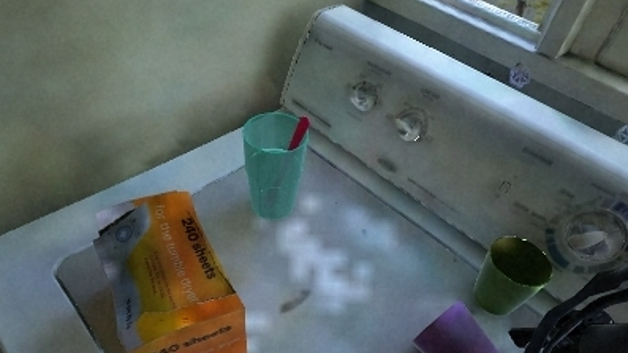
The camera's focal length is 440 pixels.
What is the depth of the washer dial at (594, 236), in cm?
54.8
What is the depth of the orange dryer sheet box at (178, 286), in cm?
41.3
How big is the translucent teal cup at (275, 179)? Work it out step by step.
Physical size ≈ 15.5 cm
Opposite edges: (275, 112), (275, 219)
Apparent size = 219 − 112 = 107 px
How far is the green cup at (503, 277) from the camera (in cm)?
56.5
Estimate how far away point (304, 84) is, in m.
0.784
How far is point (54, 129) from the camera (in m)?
0.628
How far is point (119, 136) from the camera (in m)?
0.713
